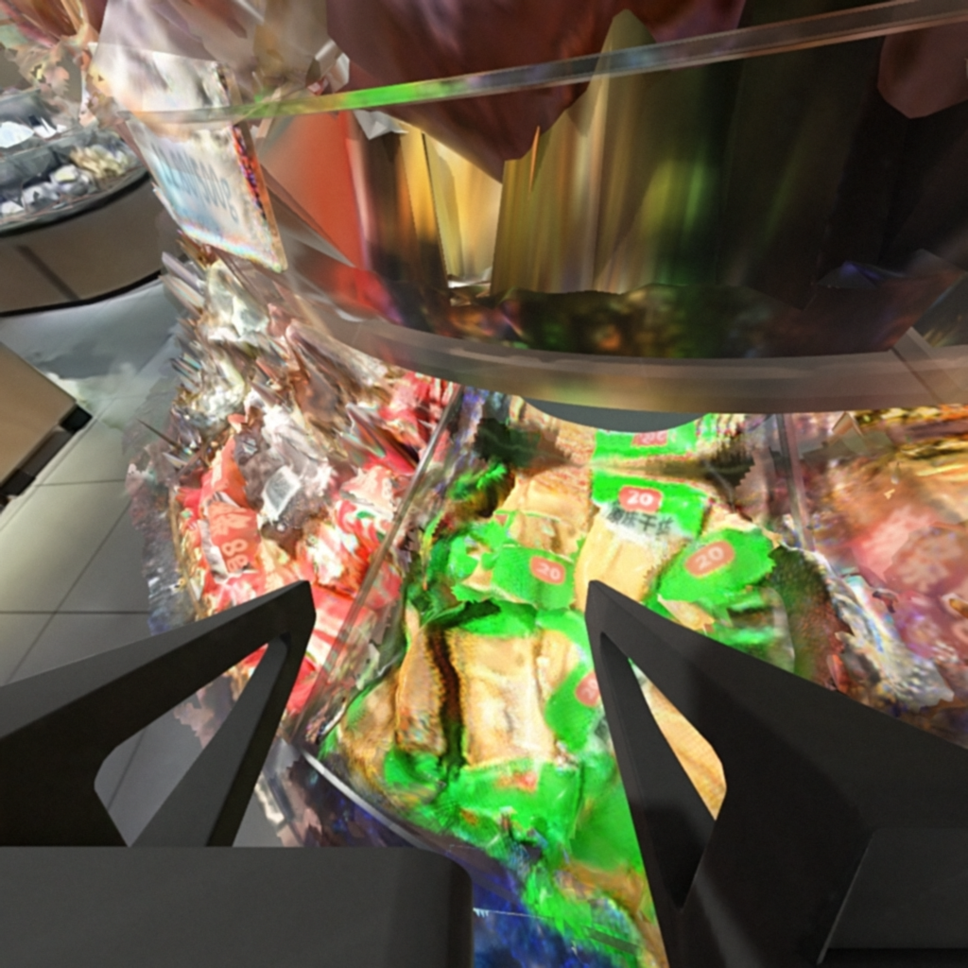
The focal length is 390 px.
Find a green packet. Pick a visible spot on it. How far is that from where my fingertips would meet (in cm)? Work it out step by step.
Where the fingertips would meet: pixel (449, 599), depth ≈ 11.3 cm
Green packet: pixel (523, 585), depth ≈ 22.0 cm
Ahead = object depth - fingertip depth = 22.0 - 11.3 = 10.7 cm
Right of the fingertips ≈ 3.2 cm
Down from the fingertips ≈ 2.4 cm
Straight-line distance = √(ahead² + right² + down²) = √(10.7² + 3.2² + 2.4²) = 11.4 cm
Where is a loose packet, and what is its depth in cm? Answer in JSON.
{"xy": [375, 482], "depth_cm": 25.0}
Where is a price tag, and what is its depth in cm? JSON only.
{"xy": [247, 214], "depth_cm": 12.1}
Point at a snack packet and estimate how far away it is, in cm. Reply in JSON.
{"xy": [275, 481], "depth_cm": 26.5}
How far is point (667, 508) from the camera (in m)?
0.209
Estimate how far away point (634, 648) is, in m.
0.079
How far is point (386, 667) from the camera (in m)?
0.248
